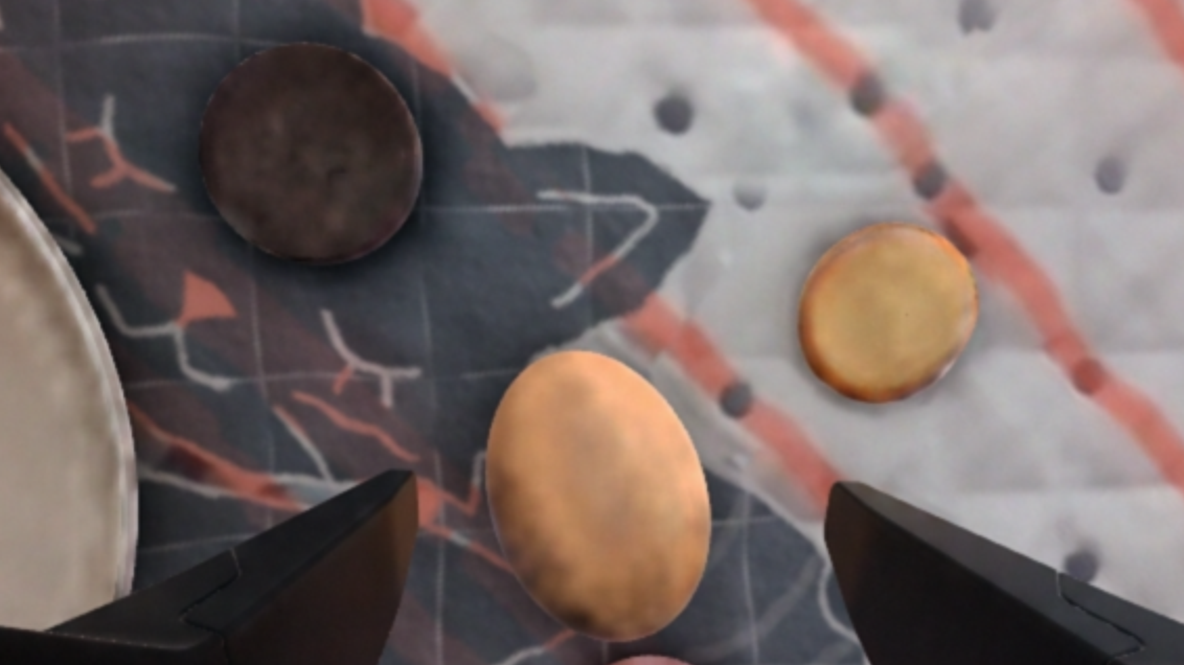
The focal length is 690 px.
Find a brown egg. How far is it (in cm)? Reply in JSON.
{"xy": [624, 532], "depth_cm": 12.1}
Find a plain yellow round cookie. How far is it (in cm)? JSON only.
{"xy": [902, 285], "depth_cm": 15.7}
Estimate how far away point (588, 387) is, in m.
0.128
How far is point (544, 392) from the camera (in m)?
0.129
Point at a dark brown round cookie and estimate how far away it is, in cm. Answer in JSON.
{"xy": [308, 153], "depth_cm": 14.5}
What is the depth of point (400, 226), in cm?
15.4
